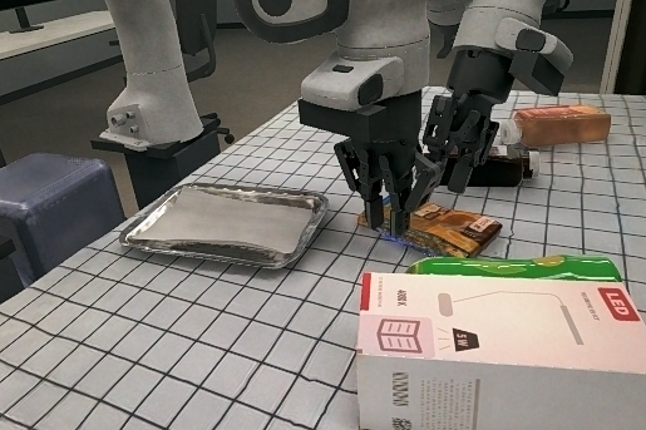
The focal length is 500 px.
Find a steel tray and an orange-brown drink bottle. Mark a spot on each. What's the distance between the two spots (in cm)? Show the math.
Steel tray: pixel (222, 189), depth ≈ 77.1 cm
Orange-brown drink bottle: pixel (577, 131), depth ≈ 81.7 cm
Offset across the image ≈ 58.0 cm
Depth offset = 81.7 - 77.1 = 4.6 cm
Straight-line distance = √(offset across the image² + depth offset²) = √(58.0² + 4.6²) = 58.2 cm
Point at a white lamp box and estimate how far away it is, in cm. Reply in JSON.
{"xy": [521, 365], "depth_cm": 33.5}
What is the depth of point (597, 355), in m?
0.335
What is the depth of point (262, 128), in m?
1.050
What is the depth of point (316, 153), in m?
0.901
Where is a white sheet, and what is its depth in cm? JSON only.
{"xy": [185, 221], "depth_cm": 71.7}
